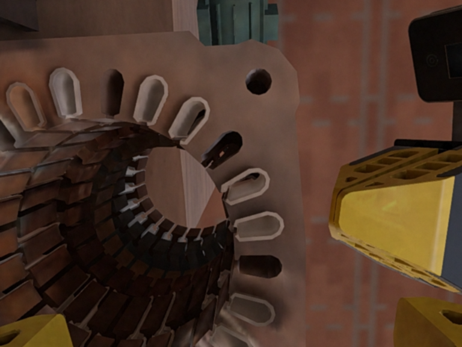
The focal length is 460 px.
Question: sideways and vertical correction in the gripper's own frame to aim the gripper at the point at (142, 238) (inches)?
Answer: left 2.0 inches, down 3.4 inches

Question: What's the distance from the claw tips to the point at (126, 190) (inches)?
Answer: 8.6 inches

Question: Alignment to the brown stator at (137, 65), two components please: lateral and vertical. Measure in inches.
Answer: left 0.9 inches, up 1.6 inches

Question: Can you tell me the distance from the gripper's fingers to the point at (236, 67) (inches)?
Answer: 2.5 inches

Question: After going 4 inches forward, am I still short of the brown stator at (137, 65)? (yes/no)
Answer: no

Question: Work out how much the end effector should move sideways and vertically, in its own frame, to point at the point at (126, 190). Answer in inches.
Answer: left 2.6 inches, down 3.0 inches

